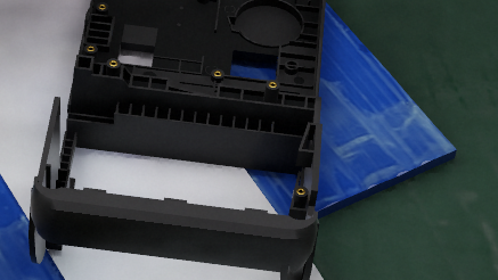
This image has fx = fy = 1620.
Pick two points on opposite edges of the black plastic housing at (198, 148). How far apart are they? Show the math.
True size ≈ 7.6 cm
Edge pixels: (44, 143), (320, 153)
Apparent size = √((320 - 44)² + (153 - 143)²) = 276 px
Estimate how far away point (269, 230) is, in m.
0.415
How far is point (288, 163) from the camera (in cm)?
48.6
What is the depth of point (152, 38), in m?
0.516
